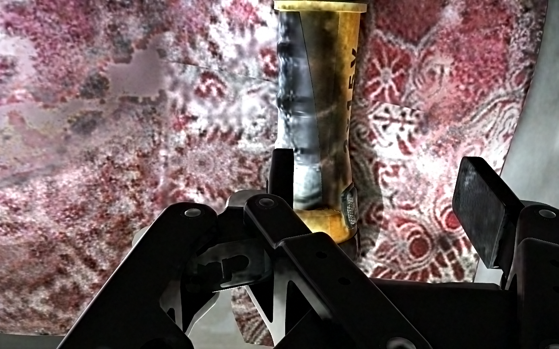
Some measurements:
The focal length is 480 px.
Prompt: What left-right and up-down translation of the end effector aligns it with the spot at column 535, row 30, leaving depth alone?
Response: Right: 10.0 centimeters / up: 3.3 centimeters

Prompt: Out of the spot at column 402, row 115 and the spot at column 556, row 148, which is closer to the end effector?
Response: The spot at column 402, row 115

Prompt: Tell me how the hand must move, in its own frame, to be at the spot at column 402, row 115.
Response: Right: 3.7 centimeters / down: 1.8 centimeters / forward: 11.5 centimeters

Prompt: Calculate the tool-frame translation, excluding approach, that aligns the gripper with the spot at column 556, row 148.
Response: Right: 14.9 centimeters / down: 4.9 centimeters

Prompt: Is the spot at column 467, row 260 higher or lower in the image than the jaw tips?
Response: Lower

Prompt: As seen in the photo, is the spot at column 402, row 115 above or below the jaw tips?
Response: Above

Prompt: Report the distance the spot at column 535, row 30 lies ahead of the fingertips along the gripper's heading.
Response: Approx. 10.7 centimeters

